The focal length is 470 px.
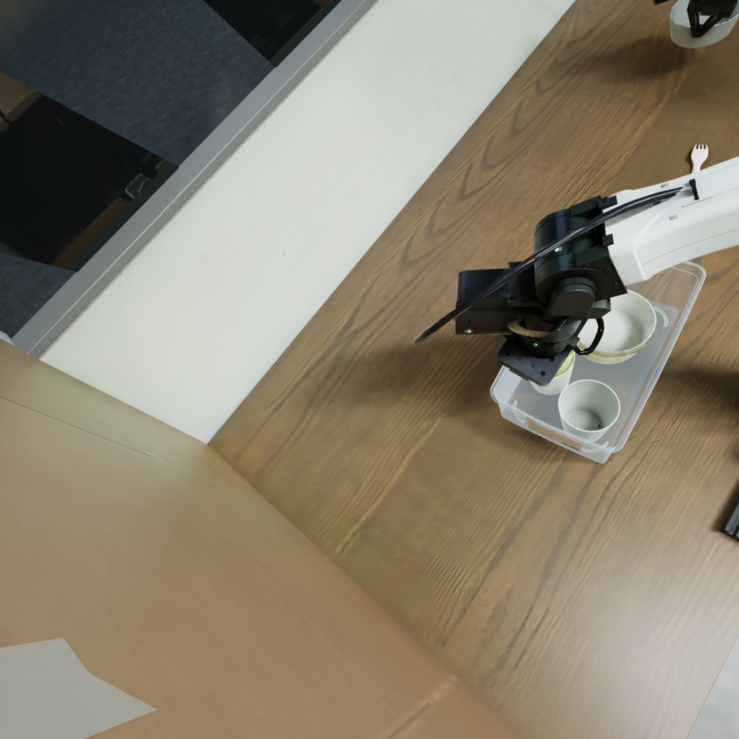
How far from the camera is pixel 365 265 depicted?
98.7cm

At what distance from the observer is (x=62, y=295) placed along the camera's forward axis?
60.9 cm

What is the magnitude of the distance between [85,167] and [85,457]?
377mm

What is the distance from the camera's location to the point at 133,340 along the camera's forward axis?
687mm

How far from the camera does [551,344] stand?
0.50m

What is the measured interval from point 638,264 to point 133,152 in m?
0.60

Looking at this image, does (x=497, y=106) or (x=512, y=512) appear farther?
(x=497, y=106)

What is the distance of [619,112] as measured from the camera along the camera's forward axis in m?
0.97

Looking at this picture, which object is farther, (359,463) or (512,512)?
(359,463)

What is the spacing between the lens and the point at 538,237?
0.41m

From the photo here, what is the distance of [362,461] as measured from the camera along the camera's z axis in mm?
791

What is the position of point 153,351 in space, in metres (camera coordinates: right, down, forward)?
(-0.332, -0.028, 0.721)

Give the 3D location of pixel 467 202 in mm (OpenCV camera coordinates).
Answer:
(205, -348, 980)

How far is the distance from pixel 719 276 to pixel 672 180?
1.694 feet

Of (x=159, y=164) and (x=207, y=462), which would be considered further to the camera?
(x=207, y=462)

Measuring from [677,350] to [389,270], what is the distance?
0.52 metres

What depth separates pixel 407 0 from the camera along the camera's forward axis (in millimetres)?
781
